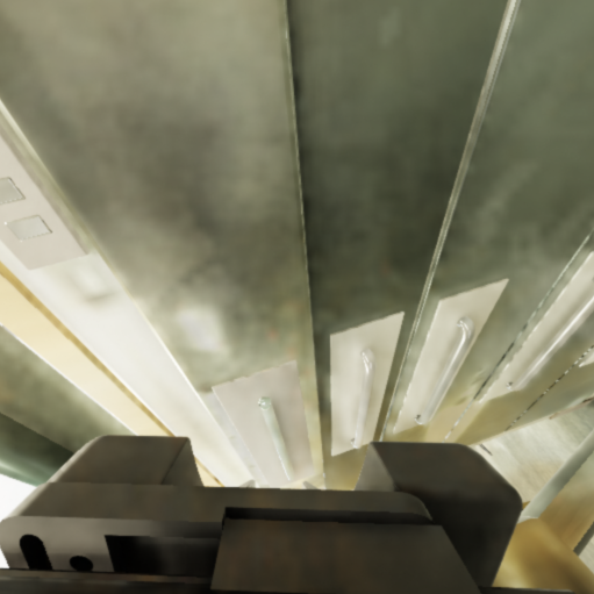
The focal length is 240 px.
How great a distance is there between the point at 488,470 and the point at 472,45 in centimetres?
14.3

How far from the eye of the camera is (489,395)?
339 mm

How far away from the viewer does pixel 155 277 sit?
97 mm

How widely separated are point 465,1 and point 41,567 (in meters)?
0.183

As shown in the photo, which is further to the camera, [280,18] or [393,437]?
[393,437]

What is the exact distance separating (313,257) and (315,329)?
52 mm

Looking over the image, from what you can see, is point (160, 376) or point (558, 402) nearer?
point (160, 376)

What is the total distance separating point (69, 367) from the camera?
0.116 m

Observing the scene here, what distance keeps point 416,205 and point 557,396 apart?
54.0 centimetres

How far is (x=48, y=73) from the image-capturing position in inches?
2.51

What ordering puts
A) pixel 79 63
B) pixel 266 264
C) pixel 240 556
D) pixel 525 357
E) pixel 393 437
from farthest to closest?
pixel 393 437
pixel 525 357
pixel 266 264
pixel 79 63
pixel 240 556

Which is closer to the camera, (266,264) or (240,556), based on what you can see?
(240,556)

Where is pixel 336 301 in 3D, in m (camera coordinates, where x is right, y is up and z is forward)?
(0.022, -0.006, 0.157)

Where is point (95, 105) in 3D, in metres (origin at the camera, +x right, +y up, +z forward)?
(-0.057, 0.052, 0.070)

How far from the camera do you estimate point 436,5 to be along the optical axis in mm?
101

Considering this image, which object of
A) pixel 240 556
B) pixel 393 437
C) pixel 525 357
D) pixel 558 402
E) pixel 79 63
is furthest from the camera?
pixel 558 402

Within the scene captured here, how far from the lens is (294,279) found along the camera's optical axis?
0.402 ft

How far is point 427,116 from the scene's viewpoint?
11.9 cm

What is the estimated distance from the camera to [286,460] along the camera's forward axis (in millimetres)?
217

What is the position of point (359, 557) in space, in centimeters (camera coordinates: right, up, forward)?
(0.7, -3.1, 2.6)

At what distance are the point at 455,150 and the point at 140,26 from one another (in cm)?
12.8

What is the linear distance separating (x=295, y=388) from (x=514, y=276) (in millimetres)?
183

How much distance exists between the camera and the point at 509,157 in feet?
0.477
